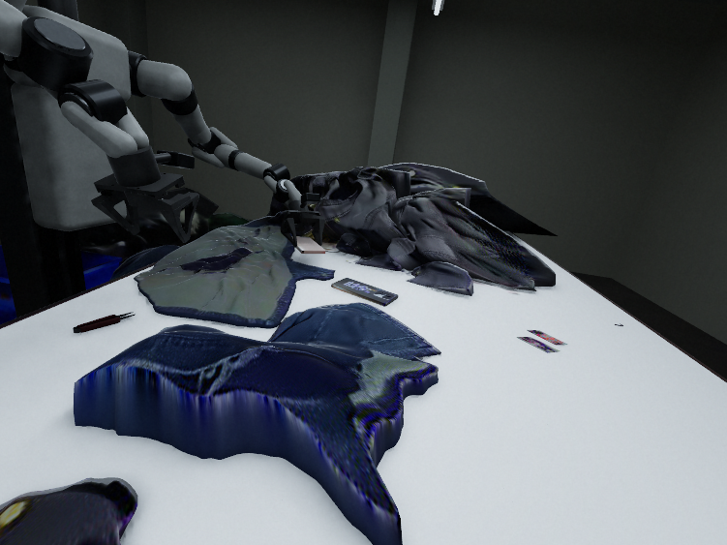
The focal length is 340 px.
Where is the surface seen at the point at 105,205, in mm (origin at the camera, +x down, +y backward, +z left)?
(-101, -512, 386)

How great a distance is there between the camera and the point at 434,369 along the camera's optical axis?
56.3 centimetres

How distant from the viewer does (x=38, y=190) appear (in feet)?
2.324

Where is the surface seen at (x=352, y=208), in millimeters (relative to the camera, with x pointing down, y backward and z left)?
(-210, -1110, 33)

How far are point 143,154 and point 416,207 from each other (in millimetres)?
797

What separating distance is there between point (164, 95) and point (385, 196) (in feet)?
2.182

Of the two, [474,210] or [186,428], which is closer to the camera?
[186,428]

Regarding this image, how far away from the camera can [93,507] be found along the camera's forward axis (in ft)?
0.927

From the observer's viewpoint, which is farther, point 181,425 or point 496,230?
point 496,230

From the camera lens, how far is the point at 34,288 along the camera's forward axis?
2.740 feet

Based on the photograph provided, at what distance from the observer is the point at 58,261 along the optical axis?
2.801 feet

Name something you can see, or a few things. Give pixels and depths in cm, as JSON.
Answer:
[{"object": "black phone", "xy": [361, 287], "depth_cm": 87.9}, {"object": "small dark red snips", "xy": [110, 318], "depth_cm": 59.7}, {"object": "grey-green garment", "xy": [224, 289], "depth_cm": 73.2}, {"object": "blue denim garment", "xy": [305, 403], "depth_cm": 38.9}]

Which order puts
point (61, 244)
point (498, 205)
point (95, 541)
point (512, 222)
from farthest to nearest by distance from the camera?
point (512, 222) → point (498, 205) → point (61, 244) → point (95, 541)

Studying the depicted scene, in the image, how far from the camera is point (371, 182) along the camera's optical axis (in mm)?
1142

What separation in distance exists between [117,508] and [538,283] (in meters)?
1.154

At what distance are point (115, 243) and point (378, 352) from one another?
7.647ft

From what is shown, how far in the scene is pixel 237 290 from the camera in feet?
2.481

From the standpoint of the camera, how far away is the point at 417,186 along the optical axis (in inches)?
57.99
